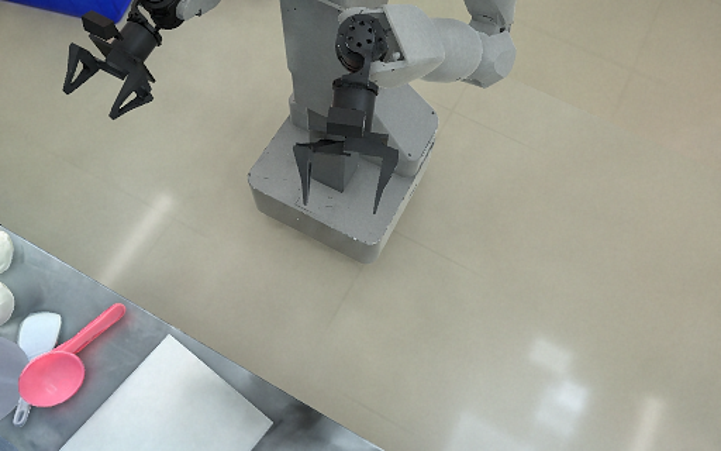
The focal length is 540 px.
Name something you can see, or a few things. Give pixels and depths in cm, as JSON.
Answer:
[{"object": "white rice paddle", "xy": [45, 324], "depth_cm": 99.2}, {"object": "pink scoop", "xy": [57, 377], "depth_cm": 95.7}]

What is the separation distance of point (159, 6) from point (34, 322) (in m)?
0.608

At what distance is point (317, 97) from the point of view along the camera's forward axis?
135.7cm

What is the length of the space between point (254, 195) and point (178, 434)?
1.034 metres

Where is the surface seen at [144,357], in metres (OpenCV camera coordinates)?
(-0.391, 0.238, 0.983)

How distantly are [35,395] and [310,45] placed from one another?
2.813 feet

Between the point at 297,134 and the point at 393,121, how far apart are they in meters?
0.366

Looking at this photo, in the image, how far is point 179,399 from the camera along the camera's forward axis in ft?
3.126

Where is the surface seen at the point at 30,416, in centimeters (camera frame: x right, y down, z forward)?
(-56.8, 32.8, 93.6)

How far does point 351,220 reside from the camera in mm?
1763

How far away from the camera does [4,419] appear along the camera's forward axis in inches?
36.70

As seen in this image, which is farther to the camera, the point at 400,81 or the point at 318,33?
the point at 318,33

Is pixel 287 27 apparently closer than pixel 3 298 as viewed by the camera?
No

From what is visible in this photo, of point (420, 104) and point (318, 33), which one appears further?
point (420, 104)

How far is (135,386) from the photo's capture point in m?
0.958

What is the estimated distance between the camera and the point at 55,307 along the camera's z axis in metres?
1.012

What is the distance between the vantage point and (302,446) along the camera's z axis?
3.071 ft

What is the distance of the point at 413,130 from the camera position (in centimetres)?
174.7
